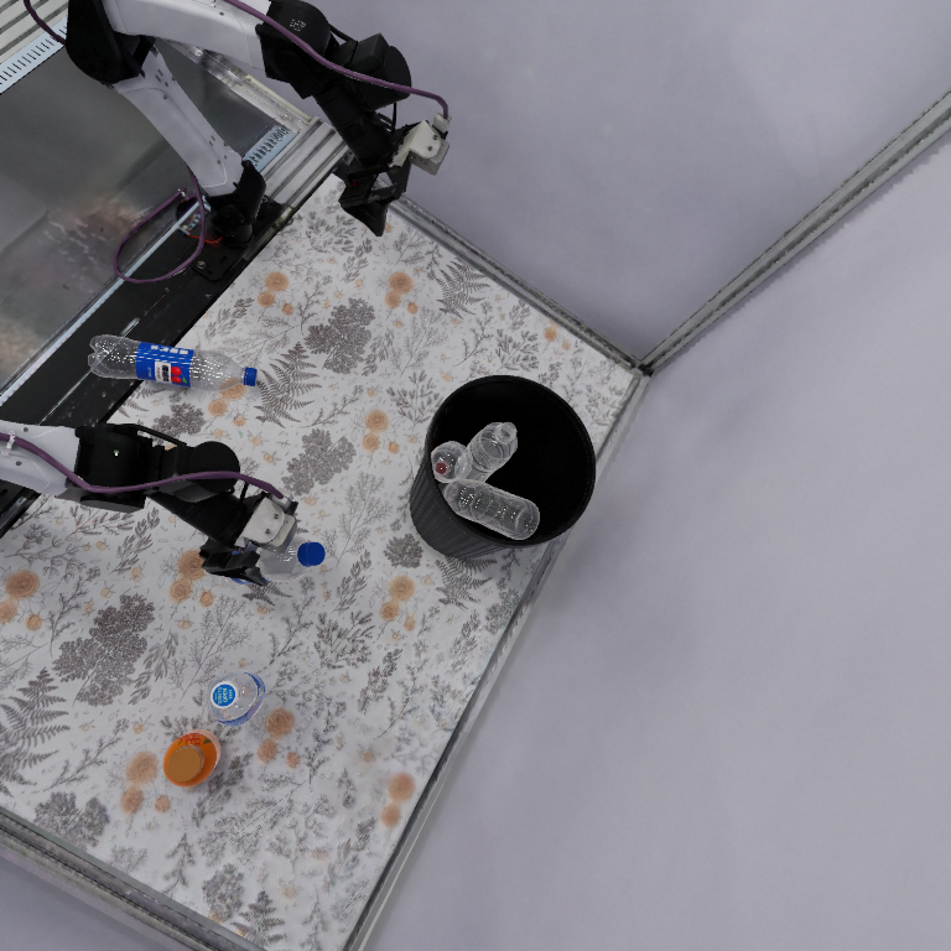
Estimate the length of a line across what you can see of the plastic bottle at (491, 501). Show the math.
Real size ≈ 6.2 cm
Endpoints: (482, 524), (497, 487)
Size in the image = √((497 - 482)² + (524 - 487)²) = 40 px
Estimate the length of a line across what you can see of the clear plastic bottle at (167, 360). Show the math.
Real size ≈ 5.8 cm
Endpoints: (165, 383), (170, 346)
Size in the image = √((170 - 165)² + (383 - 346)²) = 37 px
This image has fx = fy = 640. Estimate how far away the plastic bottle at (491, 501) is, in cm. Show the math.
Distance from the camera = focal length · real size / size in the image = 640 · 6.2 / 40 = 99.2 cm
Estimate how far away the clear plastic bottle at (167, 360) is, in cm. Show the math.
Distance from the camera = focal length · real size / size in the image = 640 · 5.8 / 37 = 100.3 cm
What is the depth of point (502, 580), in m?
1.091
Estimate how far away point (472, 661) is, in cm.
103.9
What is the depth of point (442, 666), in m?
1.024
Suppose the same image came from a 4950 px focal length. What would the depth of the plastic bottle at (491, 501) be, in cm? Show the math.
Distance from the camera = focal length · real size / size in the image = 4950 · 6.2 / 40 = 767.2 cm
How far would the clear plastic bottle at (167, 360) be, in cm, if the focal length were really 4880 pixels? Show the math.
Distance from the camera = focal length · real size / size in the image = 4880 · 5.8 / 37 = 765.0 cm
